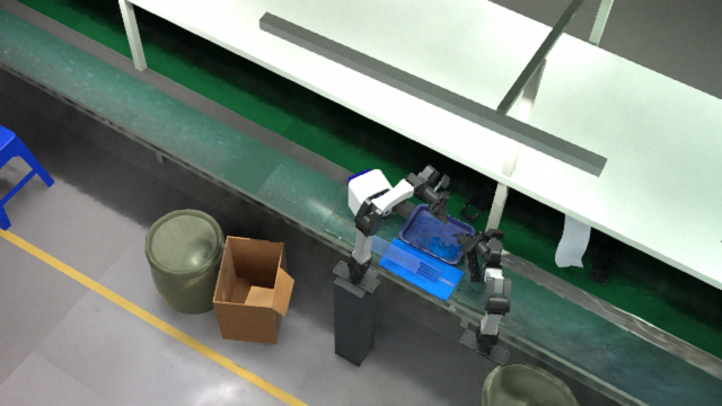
Query: Please determine how far apart the blue mat at column 412, row 263 and the spot at column 719, row 341 are. Answer in m.
Result: 1.30
Query: Please determine how far apart the spot at column 547, row 125 and the hanging white strip at column 572, row 245 are. Answer in m.
Result: 0.49
Query: Please determine how far apart the spot at column 613, row 341 and the spot at column 325, row 158 are. Answer in m.
Result: 1.50
Query: Please determine how far apart the spot at column 130, row 252 and the spot at column 586, row 125 are. Answer in m.
Result: 2.44
Query: i need the depth for the hanging white strip at column 572, row 245
Answer in m.
Result: 3.56
Query: Is the spot at column 325, row 158 less than 6 m out from the lens?
Result: Yes.
